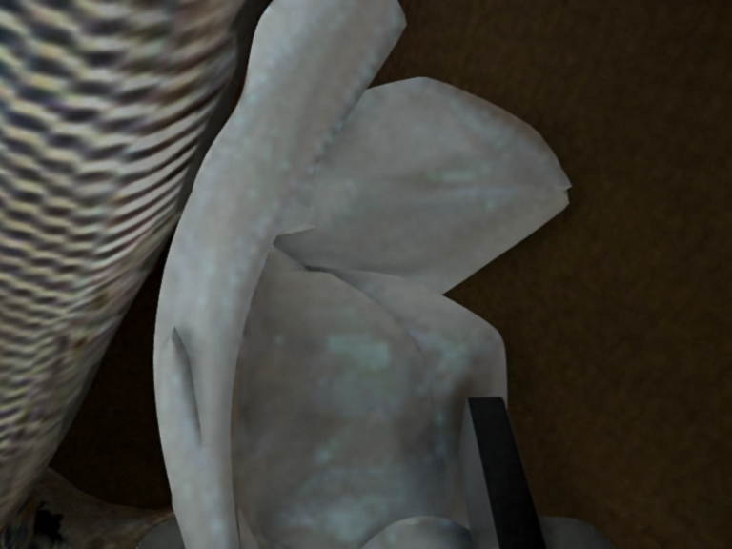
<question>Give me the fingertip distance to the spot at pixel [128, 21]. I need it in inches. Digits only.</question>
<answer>4.0</answer>
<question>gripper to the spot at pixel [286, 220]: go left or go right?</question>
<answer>left</answer>
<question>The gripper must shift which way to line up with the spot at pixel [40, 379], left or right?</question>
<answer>left</answer>
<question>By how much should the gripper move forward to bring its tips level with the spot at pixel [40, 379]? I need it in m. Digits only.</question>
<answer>0.055</answer>
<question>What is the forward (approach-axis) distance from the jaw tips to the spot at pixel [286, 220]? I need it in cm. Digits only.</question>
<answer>2.0</answer>
